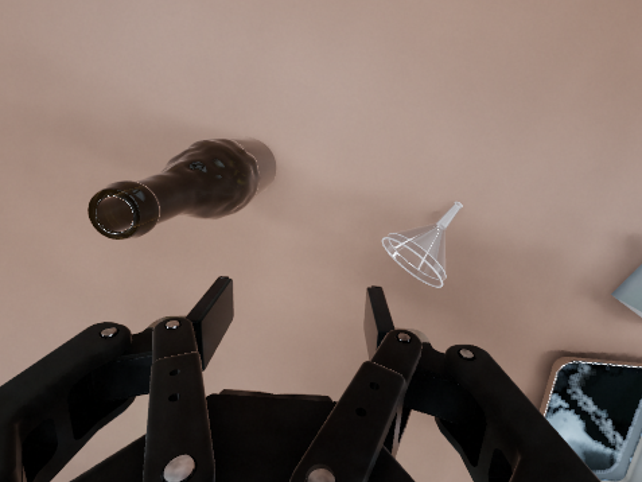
what is distance of the point at (96, 273) to the camera
(Unit: centimeters) A rough figure will do. Just the number.
52

For this image, is the dark glass bottle near (186, 191) less than 30 centimeters away from the camera?
yep

What's the as-the-crow-flies distance from the point at (67, 69) to the dark glass bottle near (186, 191)? (Unit: centimeters) A rough figure will do. Just the number.
37

is the camera less than 100 centimeters away from the point at (67, 69)
yep

Could you estimate how far the point at (186, 438) is from the camera? (Unit: centimeters) A rough figure will do. Just the number.
7

How long would a straight line from the point at (88, 20) to the point at (96, 273) be? (Unit: centimeters) A rough figure will do. Just the number.
35

What's the depth to the point at (88, 20)? (Unit: centimeters) A rough figure will do. Just the number.
40

